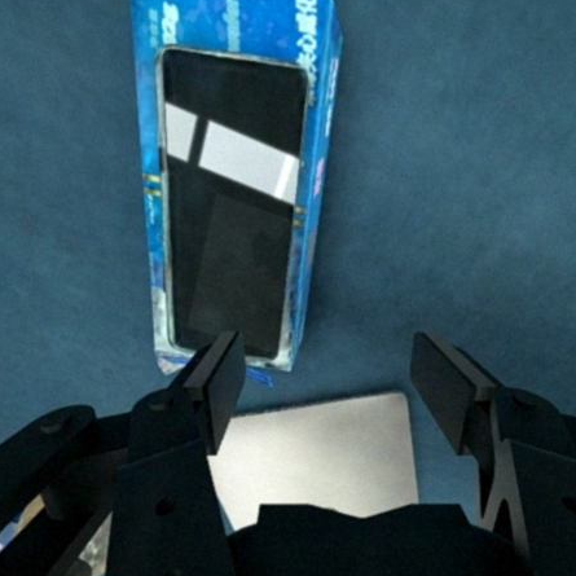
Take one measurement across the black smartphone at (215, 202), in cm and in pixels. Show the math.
True size ≈ 7.3 cm
Edge pixels: (160, 196), (294, 211)
Apparent size = √((294 − 160)² + (211 − 196)²) = 135 px
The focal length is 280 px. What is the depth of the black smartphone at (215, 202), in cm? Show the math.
Depth = focal length × true size / apparent size = 280 × 7.3 / 135 = 15.1 cm
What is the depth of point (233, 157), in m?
0.14
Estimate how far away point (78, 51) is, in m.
0.17
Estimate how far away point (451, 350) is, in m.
0.09
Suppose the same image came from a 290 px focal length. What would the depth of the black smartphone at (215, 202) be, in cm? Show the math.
Depth = focal length × true size / apparent size = 290 × 7.3 / 135 = 15.7 cm
